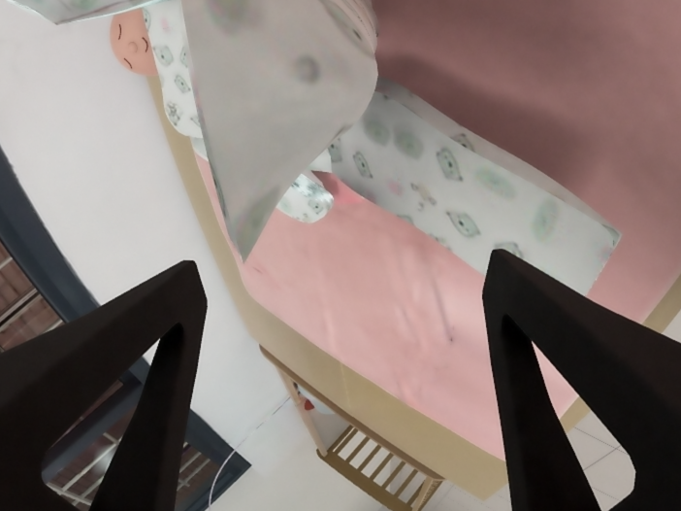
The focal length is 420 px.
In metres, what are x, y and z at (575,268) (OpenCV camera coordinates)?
(0.119, 0.009, 0.190)

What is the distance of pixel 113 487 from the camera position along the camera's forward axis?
0.07 m

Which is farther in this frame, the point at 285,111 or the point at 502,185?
the point at 502,185

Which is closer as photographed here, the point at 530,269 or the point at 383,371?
the point at 530,269

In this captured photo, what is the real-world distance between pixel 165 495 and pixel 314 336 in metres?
0.75

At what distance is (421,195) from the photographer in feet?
0.85

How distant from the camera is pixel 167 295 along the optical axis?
0.08 meters

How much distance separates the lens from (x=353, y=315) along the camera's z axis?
0.62 metres

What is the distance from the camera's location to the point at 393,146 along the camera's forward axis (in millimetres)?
257

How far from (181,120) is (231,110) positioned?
321 millimetres

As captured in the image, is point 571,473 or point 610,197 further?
point 610,197

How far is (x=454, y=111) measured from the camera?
11.18 inches

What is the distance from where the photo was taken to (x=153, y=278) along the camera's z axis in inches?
3.11

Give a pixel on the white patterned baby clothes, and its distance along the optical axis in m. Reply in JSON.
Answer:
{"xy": [267, 115], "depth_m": 0.098}

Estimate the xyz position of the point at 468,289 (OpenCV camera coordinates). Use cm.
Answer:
(12.6, 3.5, 40.4)

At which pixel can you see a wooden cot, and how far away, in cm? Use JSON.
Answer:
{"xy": [320, 421], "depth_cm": 187.8}

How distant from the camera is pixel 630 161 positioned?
0.21 meters

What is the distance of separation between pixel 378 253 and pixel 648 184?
0.30 metres

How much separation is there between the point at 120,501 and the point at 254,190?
8.2 cm
